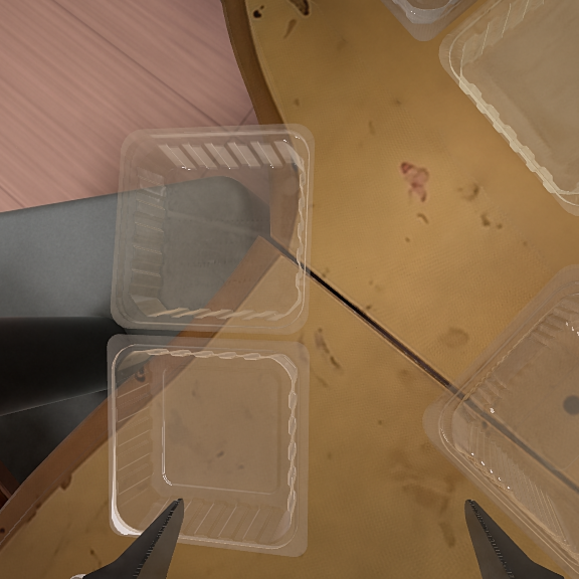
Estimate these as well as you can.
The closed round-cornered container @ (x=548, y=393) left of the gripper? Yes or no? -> No
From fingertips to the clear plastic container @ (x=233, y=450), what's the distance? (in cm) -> About 11.1cm
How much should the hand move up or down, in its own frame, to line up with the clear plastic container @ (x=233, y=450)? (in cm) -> Down 4.8cm
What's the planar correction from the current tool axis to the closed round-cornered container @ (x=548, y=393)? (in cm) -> Right 8.5cm / up 1.8cm
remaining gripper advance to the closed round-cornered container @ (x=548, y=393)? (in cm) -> About 3.1cm
